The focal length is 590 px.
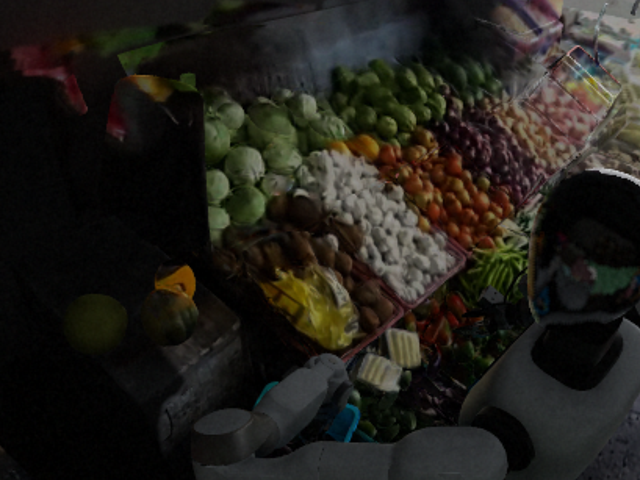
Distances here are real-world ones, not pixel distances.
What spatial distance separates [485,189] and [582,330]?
1319mm

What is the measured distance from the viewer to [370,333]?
155.4 cm

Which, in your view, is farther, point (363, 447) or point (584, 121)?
point (584, 121)

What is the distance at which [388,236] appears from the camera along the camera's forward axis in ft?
5.591

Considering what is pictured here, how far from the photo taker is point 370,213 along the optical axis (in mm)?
1698

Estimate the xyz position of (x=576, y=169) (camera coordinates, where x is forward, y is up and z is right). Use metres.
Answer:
(2.266, 0.272, 1.059)

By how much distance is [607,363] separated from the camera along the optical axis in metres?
0.724

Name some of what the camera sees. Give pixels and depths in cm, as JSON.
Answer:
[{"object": "green pumpkin", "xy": [174, 315], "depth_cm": 130.2}]

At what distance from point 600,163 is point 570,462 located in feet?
6.439

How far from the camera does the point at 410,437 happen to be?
733mm

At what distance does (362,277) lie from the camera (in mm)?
1637

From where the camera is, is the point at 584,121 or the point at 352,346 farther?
the point at 584,121

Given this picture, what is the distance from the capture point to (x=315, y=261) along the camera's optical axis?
150.4cm

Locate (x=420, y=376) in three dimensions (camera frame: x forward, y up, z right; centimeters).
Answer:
(158.7, -37.8, 27.3)

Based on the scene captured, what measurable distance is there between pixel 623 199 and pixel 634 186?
2.7 centimetres

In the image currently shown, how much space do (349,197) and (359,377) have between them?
513 millimetres

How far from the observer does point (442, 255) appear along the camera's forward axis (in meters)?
1.760

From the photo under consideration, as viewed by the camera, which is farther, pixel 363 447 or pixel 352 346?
pixel 352 346
